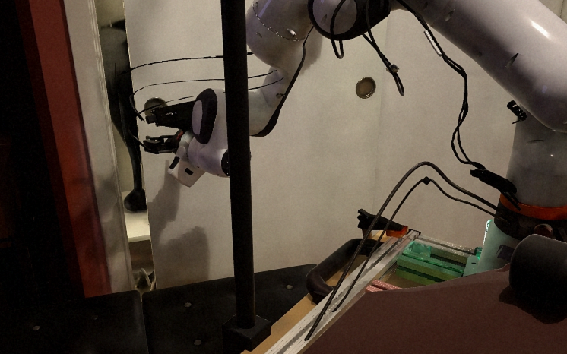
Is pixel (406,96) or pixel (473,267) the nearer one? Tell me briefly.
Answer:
Should be pixel (473,267).
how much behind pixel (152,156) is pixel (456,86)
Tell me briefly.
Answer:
0.9 ft.
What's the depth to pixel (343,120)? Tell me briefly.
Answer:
Approximately 5.3 ft.
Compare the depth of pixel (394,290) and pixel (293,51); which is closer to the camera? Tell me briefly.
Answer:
Pretty sure it's pixel (394,290).
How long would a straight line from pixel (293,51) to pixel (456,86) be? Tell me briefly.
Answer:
About 3.0 ft.
